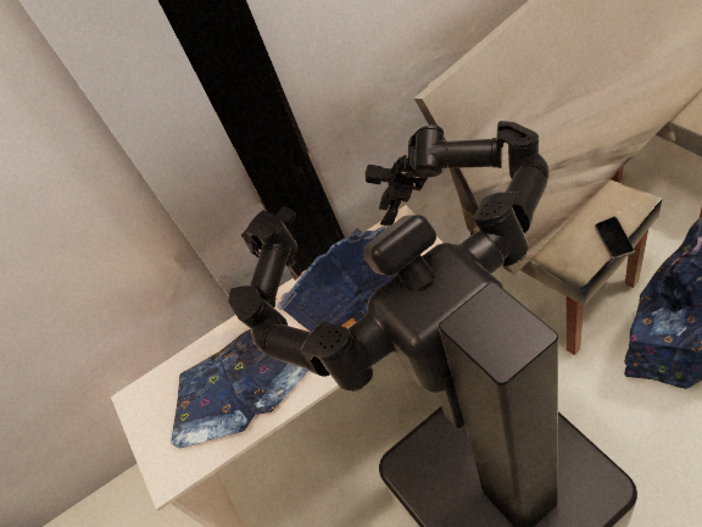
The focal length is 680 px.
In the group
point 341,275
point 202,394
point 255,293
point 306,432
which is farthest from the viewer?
point 306,432

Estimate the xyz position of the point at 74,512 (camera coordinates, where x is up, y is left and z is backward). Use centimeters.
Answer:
(-101.2, 112.1, -276.6)

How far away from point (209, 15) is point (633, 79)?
148.8 cm

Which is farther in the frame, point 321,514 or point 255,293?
point 321,514

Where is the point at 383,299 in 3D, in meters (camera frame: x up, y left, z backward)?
(-0.078, -0.070, -1.489)

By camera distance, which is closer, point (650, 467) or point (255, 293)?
point (255, 293)

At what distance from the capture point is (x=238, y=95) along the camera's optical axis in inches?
76.73

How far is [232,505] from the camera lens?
259.4 cm

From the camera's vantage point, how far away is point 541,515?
200.0 cm

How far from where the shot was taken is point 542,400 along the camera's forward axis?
1.400 metres

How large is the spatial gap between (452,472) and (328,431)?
2.220 ft

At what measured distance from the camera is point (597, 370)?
2.592 metres

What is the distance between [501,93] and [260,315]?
1035 millimetres

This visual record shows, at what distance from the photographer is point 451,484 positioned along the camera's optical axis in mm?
2152

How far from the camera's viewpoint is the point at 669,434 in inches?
94.29

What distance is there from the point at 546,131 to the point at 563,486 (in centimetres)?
111.4

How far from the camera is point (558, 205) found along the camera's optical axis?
234.3cm
